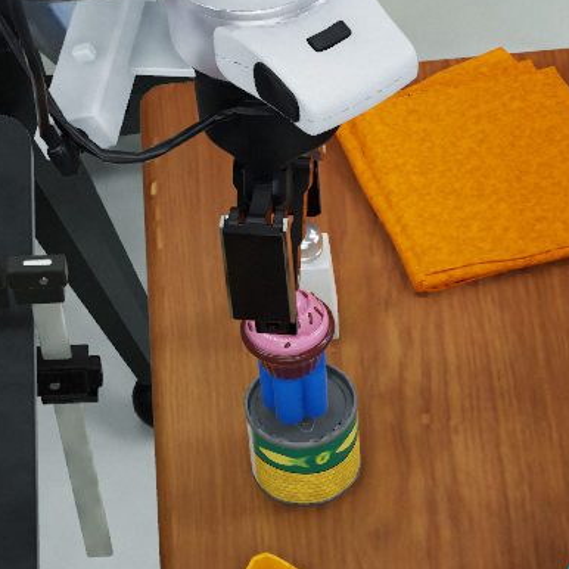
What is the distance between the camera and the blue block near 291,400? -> 1.50 m
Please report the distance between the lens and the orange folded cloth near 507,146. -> 1.72 m
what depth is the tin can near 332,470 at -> 1.53 m
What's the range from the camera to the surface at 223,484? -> 1.57 m
